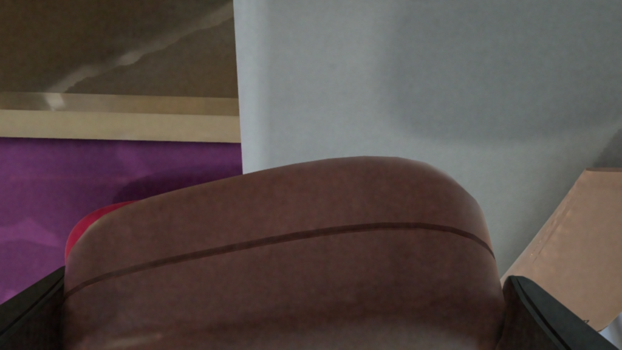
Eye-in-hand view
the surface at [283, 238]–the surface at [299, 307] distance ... 0.9 centimeters.
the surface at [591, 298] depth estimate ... 20.1 centimeters.
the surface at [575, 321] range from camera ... 8.2 centimeters.
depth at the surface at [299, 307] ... 7.0 centimeters.
